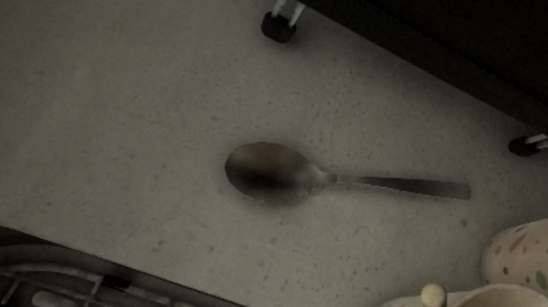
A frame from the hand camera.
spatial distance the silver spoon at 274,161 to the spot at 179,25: 9 cm.
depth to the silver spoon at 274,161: 29 cm.
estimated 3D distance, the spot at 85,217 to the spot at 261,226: 8 cm.
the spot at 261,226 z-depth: 29 cm.
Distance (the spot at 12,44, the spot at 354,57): 18 cm.
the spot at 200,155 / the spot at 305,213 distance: 7 cm.
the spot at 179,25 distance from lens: 30 cm.
